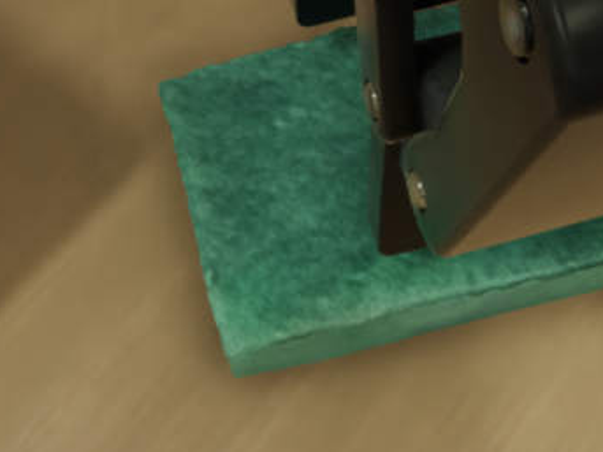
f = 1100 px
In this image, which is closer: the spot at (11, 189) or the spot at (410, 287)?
spot at (410, 287)
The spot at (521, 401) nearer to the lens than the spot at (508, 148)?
no
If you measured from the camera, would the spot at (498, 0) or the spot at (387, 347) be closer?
spot at (498, 0)
